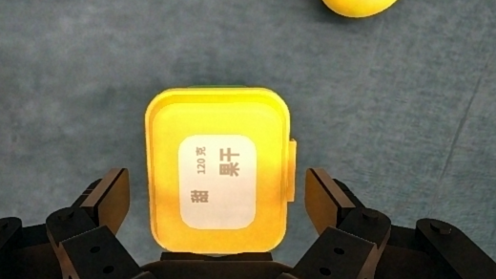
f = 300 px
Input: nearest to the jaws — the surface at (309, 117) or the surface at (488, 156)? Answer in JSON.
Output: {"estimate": "surface at (309, 117)"}
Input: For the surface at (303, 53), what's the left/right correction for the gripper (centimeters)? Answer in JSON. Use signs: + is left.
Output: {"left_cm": -6.1}
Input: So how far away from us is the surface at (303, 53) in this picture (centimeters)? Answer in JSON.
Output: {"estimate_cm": 21.0}
